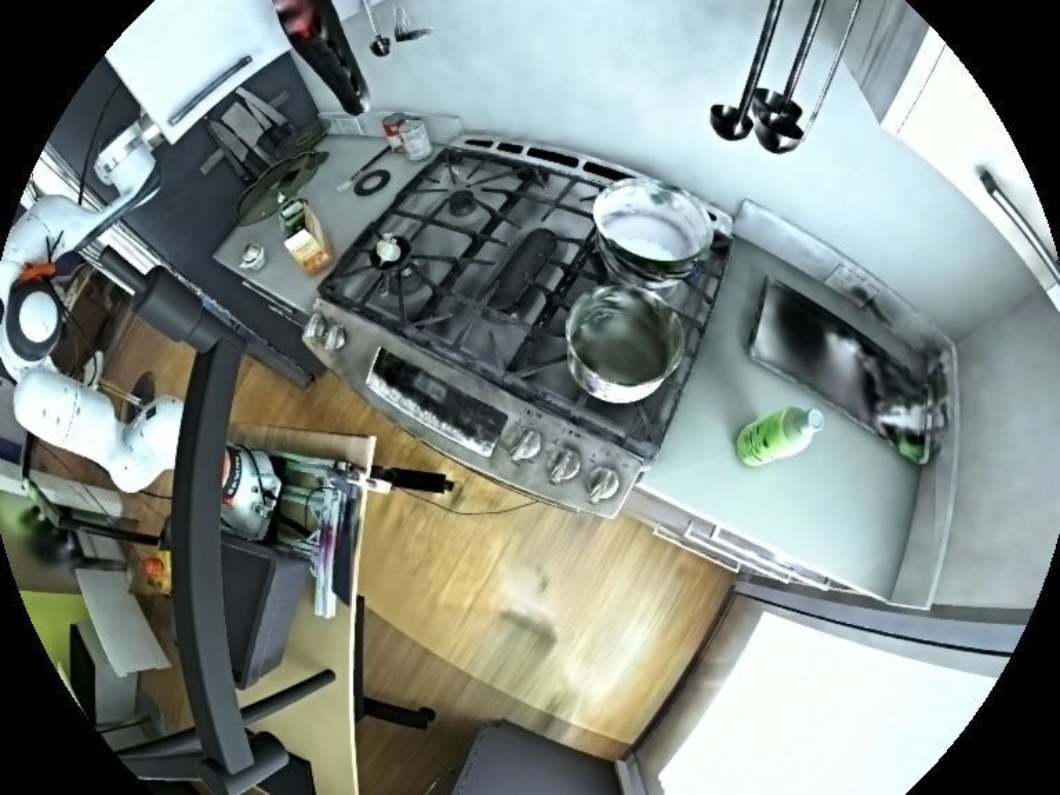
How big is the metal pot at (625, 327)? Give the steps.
Physical span ≈ 18.4 cm
Edge pixels: (578, 383), (647, 290)
Span in the image = sqrt((647 - 578)^2 + (383 - 290)^2) = 116 px
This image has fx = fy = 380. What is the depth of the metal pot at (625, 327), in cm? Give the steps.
Distance = focal length * physical span / span in the image = 380 * 18.4 / 116 = 60.3 cm
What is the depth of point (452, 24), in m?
0.54
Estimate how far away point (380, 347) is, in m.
0.69
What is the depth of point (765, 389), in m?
0.62
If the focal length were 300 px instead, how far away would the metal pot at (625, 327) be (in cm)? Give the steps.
Distance = focal length * physical span / span in the image = 300 * 18.4 / 116 = 47.6 cm
